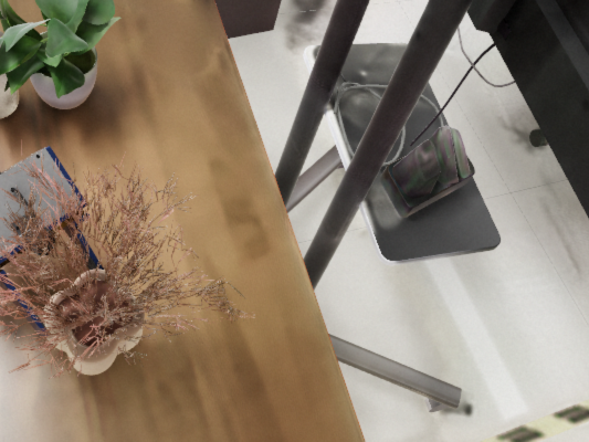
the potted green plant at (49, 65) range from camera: 101.7 centimetres
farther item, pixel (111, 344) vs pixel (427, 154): Pixel (427, 154)
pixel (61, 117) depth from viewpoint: 113.1 centimetres
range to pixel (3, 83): 105.1 centimetres
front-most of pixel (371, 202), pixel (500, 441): Pixel (371, 202)
